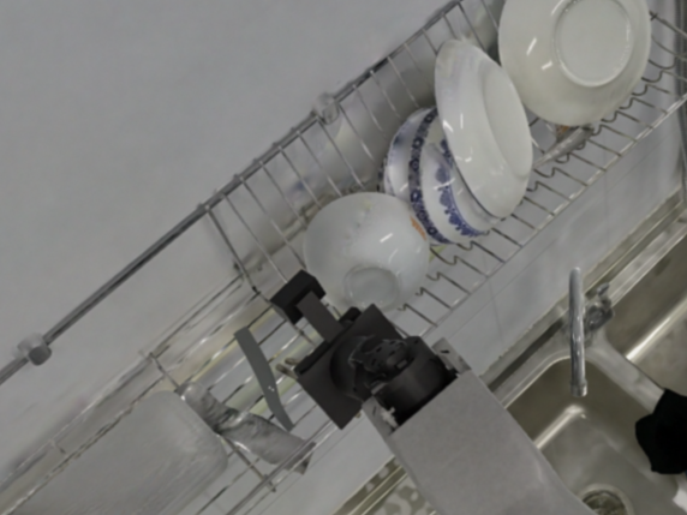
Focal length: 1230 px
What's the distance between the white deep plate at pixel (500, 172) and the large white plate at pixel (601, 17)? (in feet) 0.8 feet
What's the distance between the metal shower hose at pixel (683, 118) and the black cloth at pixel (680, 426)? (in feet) 1.6 feet
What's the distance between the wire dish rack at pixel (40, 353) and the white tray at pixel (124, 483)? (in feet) 0.5 feet
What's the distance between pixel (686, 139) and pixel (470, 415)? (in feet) 3.3 feet
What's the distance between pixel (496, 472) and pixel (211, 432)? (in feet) 1.4 feet
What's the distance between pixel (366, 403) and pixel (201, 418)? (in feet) 1.1 feet
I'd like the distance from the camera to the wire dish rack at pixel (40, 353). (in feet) 4.0 feet
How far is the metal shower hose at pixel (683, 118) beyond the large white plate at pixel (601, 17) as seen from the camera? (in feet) 1.4 feet
